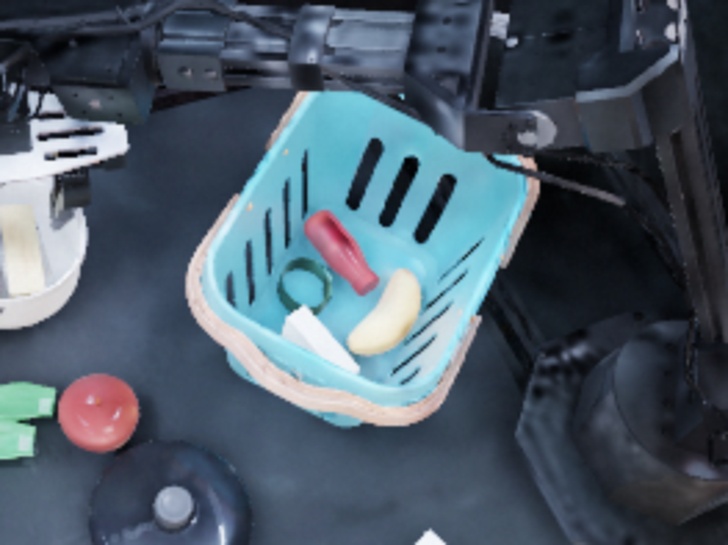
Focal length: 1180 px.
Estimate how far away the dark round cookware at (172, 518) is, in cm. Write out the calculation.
Physical span ≈ 11.3 cm
Opposite edges: (88, 518), (251, 518)
Span in pixels = 251 - 88 = 163 px
Depth = focal length × physical span / span in pixels = 1180 × 11.3 / 163 = 81.8 cm
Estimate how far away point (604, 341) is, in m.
0.92
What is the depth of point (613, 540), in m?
0.84
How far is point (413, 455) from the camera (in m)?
0.88
